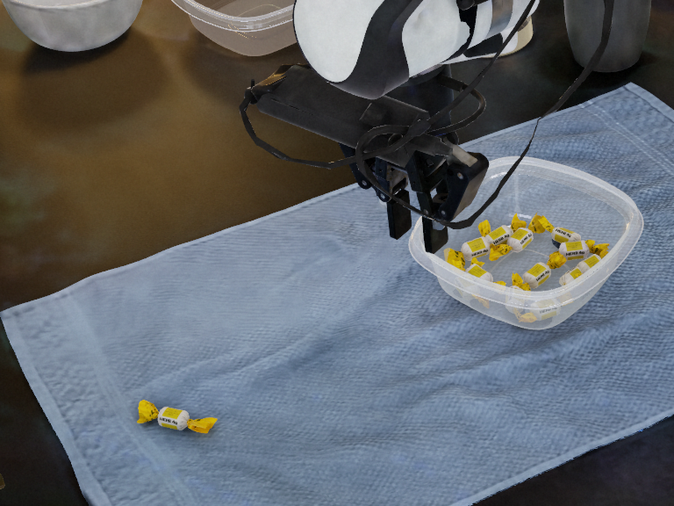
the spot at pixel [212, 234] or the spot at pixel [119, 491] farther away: The spot at pixel [212, 234].
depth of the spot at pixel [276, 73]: 1.37 meters.
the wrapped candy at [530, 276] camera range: 1.56 meters.
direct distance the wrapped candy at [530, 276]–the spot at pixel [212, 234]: 0.30 meters.
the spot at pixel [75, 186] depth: 1.75 meters.
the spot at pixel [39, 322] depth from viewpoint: 1.58 meters.
